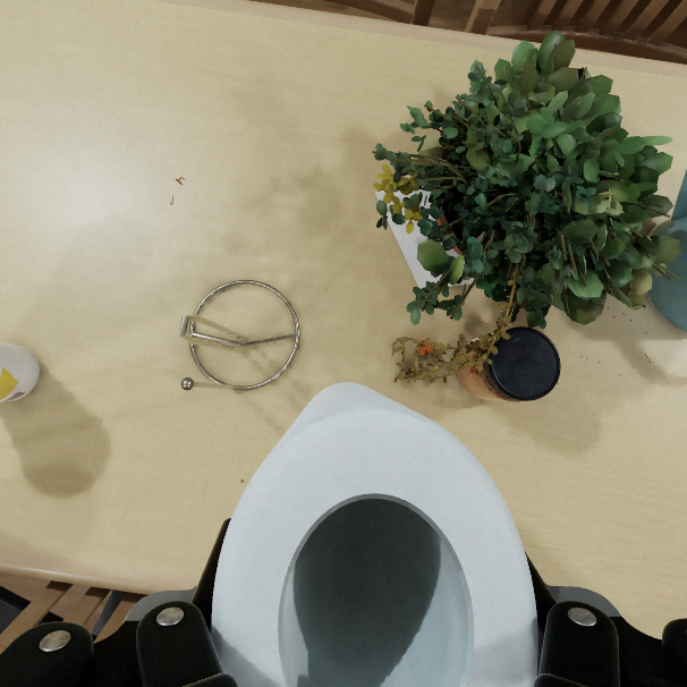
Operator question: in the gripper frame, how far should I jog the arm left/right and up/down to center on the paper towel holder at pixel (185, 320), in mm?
The sideways and vertical offset from the gripper's axis to the paper towel holder at pixel (185, 320) is 113 mm left and 30 mm up.
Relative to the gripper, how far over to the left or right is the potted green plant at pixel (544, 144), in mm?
For the potted green plant at pixel (544, 144): 189 mm right.
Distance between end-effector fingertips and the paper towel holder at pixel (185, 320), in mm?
I estimate 262 mm.
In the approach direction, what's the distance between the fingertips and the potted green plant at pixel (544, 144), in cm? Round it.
Still 36 cm.
